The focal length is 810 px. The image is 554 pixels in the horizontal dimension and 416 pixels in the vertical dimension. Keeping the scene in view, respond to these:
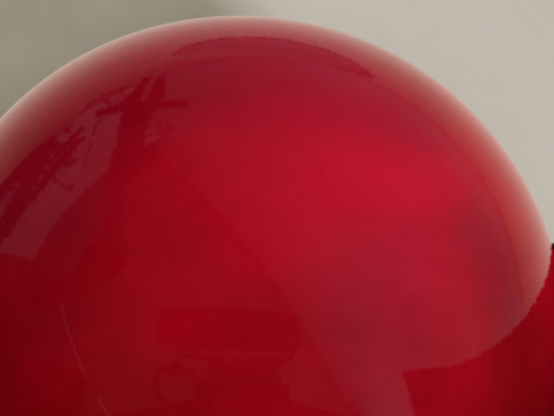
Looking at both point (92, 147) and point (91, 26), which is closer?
point (92, 147)

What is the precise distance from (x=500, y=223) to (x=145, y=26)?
0.13m

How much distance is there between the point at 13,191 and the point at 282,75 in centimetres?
3.4

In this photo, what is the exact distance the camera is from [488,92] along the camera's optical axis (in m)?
0.20

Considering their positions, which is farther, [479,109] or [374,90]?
[479,109]

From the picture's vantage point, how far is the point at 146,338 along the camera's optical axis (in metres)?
0.08

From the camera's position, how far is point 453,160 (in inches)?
3.79

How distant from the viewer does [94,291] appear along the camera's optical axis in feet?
0.27

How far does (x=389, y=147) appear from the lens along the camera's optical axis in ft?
0.30

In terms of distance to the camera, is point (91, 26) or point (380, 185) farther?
point (91, 26)

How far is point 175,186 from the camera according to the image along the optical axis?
0.09m

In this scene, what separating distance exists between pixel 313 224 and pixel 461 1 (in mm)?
139

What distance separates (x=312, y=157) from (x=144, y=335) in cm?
2.6

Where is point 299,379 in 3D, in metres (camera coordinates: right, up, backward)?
(0.002, -0.017, -0.081)

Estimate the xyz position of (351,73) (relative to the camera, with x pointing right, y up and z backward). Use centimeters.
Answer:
(0.9, 1.6, -9.9)

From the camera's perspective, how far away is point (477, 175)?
9.8 cm

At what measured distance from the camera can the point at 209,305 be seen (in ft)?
0.27

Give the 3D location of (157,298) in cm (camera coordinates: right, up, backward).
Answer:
(-1.2, -0.9, -8.2)

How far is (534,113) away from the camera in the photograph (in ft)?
0.66

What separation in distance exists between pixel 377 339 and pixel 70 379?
3.2 cm
